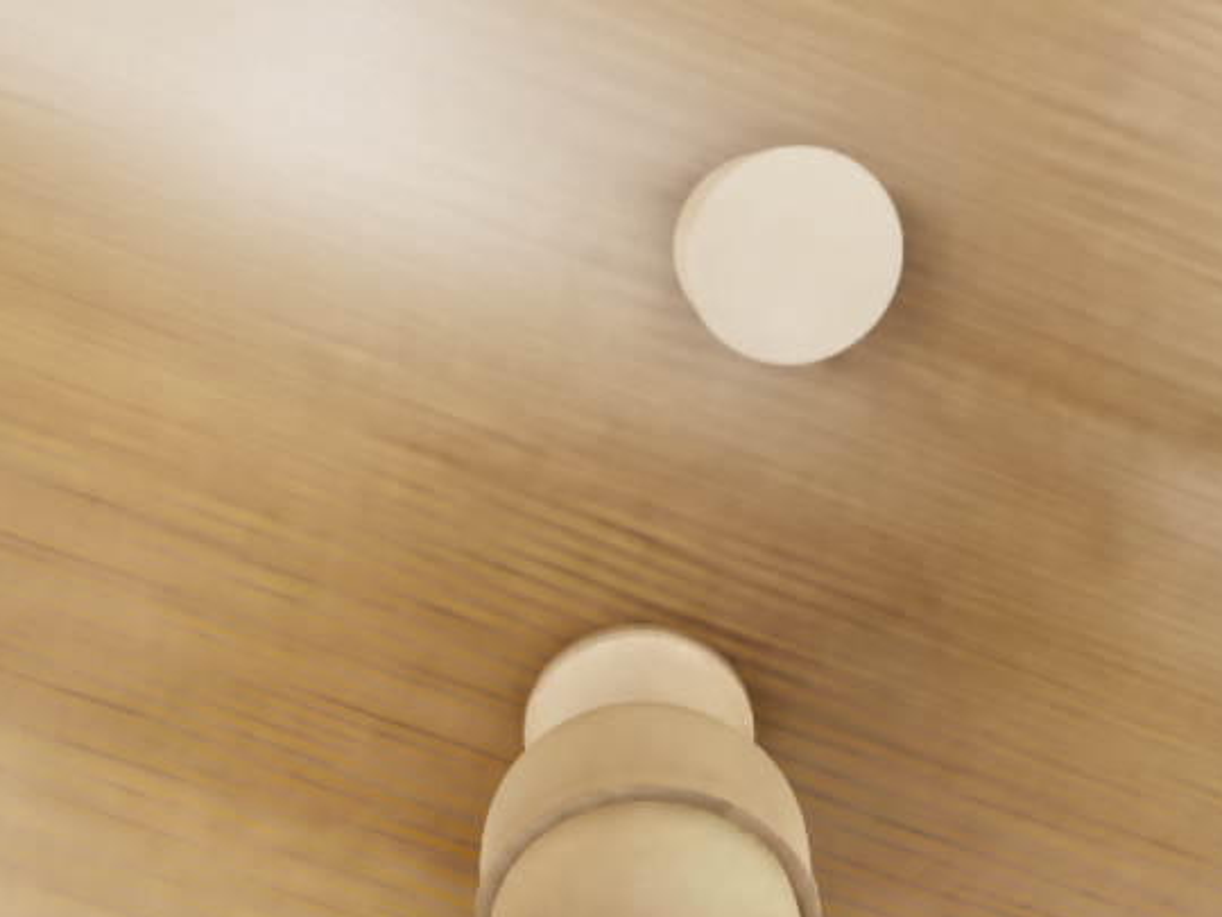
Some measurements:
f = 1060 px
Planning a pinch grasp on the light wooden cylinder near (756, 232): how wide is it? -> 3 cm.
